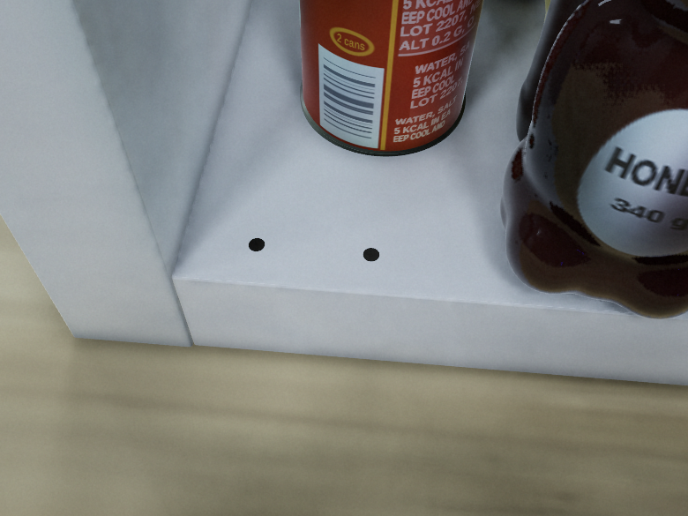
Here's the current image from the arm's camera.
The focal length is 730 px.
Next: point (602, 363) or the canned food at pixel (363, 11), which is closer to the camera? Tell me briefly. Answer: Closer: the canned food at pixel (363, 11)
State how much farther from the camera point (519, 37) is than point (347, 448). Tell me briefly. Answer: 0.048 m more distance.
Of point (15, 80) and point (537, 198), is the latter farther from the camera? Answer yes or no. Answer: Yes
